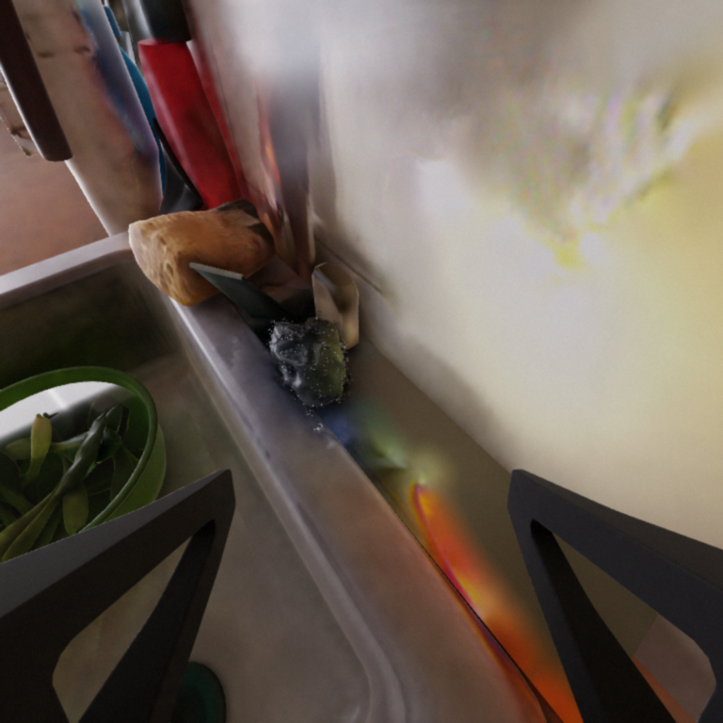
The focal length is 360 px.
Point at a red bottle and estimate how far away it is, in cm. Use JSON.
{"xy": [172, 60], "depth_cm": 28.1}
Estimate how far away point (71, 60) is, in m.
0.270
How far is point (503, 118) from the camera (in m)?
0.121
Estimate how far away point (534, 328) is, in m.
0.150
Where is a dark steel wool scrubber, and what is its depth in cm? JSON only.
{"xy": [322, 360], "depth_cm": 21.6}
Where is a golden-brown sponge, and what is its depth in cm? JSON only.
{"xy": [234, 241], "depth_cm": 27.8}
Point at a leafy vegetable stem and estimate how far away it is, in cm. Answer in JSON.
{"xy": [37, 431], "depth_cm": 29.2}
